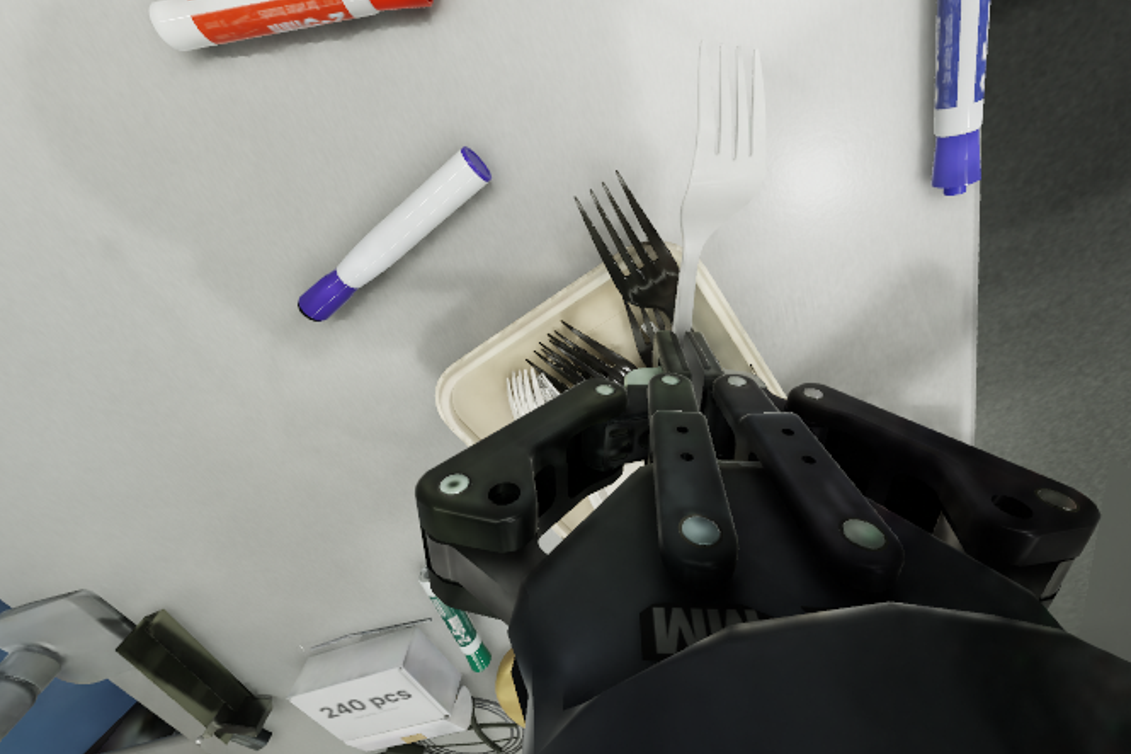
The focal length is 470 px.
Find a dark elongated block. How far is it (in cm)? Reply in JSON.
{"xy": [172, 662], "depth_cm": 41.0}
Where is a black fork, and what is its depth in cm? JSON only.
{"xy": [650, 283], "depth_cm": 20.4}
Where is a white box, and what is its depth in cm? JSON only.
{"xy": [356, 685], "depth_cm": 38.1}
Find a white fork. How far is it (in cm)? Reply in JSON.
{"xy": [718, 172], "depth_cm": 13.2}
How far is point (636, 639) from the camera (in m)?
0.064
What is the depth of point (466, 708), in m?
0.425
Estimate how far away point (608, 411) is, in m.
0.116
